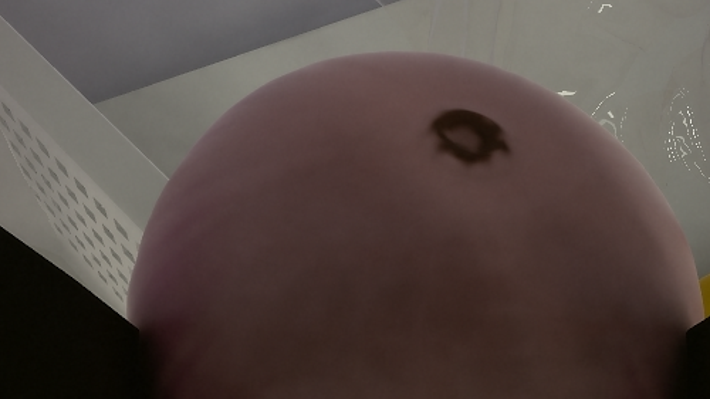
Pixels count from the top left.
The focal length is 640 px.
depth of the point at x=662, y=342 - 3 inches.
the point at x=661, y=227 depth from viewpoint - 3 inches.
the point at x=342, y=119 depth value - 3 inches.
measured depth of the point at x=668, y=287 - 3 inches.
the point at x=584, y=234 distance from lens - 3 inches.
